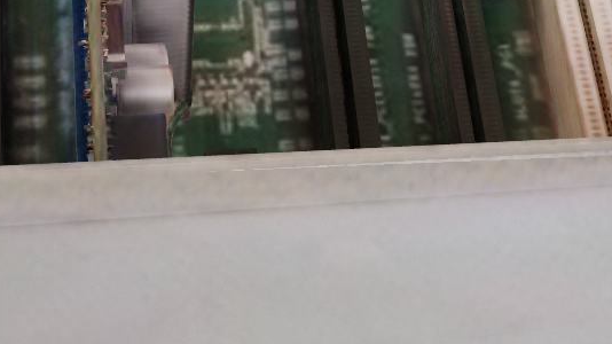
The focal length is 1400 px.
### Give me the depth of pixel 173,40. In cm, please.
19.1 cm.

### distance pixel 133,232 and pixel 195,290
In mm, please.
4 mm.

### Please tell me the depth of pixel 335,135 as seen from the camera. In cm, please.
22.7 cm.

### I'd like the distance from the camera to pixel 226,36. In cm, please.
24.8 cm.

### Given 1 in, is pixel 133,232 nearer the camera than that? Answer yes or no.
No.

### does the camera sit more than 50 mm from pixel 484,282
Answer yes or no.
Yes.

